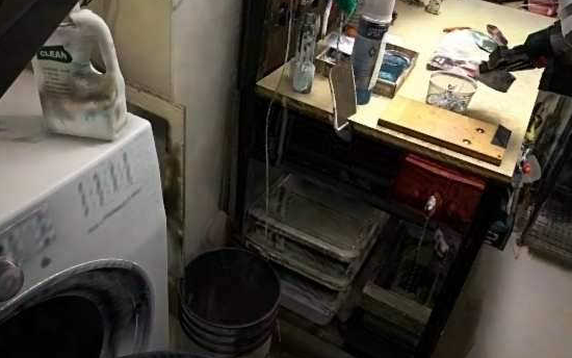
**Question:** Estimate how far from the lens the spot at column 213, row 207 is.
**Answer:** about 1385 mm

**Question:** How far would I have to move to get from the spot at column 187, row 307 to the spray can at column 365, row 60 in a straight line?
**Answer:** about 696 mm

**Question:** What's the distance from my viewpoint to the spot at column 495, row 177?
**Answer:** about 1046 mm

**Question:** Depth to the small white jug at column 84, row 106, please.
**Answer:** about 817 mm

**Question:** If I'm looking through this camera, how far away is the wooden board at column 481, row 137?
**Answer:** about 1103 mm

